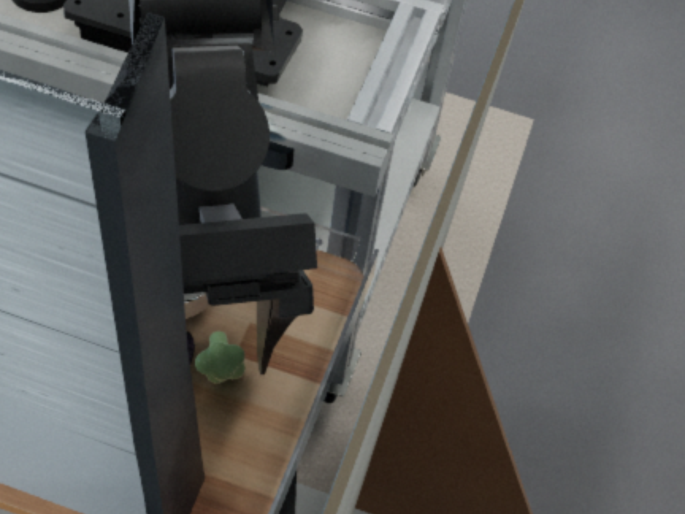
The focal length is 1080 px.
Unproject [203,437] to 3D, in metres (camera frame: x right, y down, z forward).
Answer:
(-0.092, 0.120, 0.720)

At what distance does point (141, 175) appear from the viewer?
15.81 inches

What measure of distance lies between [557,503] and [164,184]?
3.107 ft

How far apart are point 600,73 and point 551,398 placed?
602 millimetres

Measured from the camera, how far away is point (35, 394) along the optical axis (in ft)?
1.84

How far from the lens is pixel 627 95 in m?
1.68

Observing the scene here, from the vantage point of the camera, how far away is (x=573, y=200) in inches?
60.97

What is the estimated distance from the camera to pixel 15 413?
59.0 centimetres

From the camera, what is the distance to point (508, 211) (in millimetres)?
1525

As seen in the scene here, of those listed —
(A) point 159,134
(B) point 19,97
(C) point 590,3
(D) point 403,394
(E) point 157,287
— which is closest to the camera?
(B) point 19,97

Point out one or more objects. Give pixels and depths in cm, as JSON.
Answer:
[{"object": "green vegetable", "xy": [218, 370], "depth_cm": 72.4}]

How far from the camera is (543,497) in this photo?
4.185 ft

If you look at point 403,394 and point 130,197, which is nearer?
point 130,197

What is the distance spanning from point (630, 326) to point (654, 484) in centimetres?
22.6

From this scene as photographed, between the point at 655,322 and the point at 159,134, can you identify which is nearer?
the point at 159,134

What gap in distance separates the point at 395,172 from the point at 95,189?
36.70 inches

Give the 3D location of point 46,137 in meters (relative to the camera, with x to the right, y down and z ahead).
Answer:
(-0.104, -0.042, 0.382)

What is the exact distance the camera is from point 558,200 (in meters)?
1.55
